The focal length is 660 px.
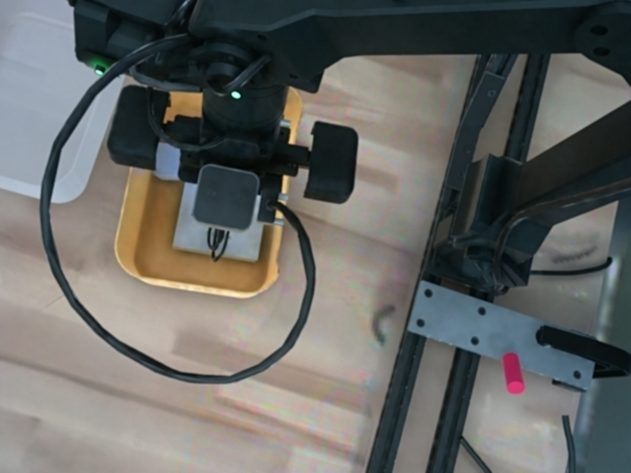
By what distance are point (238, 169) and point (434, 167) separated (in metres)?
0.272

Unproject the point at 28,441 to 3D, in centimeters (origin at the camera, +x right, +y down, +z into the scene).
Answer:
(-24.9, 17.8, 57.7)

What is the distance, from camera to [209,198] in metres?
0.460

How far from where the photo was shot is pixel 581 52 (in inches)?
10.79

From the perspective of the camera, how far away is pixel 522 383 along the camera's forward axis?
23.21 inches

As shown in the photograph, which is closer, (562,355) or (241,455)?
(241,455)

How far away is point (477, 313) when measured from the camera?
636mm

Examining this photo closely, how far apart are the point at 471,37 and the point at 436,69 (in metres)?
0.436

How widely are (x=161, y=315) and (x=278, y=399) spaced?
0.134 meters

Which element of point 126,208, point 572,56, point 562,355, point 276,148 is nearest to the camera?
point 276,148

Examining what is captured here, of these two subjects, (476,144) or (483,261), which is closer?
(483,261)

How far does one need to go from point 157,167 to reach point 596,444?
4.291 ft

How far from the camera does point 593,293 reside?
27.01 inches

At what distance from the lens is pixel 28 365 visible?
0.591 m

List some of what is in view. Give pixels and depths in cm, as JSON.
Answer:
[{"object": "black bundled cord", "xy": [221, 233], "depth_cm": 57.4}]

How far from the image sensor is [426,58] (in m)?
0.717

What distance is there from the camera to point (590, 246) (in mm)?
697

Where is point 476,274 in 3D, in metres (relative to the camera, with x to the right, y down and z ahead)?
(0.136, 0.032, 0.560)
